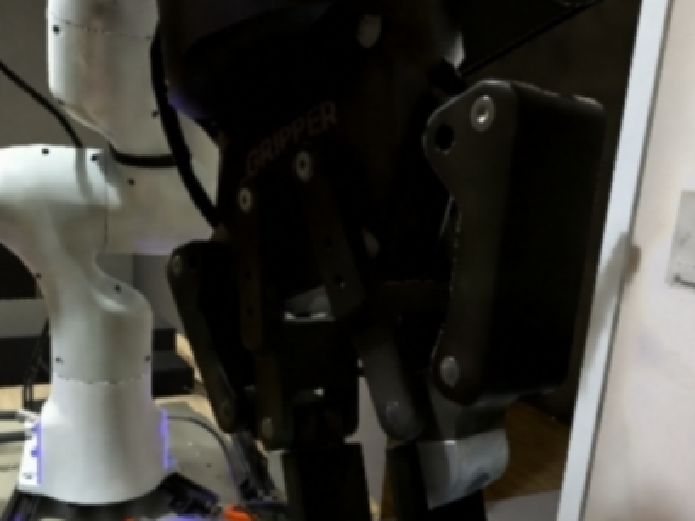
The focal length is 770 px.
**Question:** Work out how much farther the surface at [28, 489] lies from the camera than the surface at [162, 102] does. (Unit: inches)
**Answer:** 22.7 inches.

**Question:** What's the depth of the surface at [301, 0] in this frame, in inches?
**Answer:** 6.4 inches.

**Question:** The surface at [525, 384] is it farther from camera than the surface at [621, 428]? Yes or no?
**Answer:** No.

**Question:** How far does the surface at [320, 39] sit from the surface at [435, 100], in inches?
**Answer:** 1.2 inches.

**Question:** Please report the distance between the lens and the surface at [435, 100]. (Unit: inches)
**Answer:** 6.3 inches.

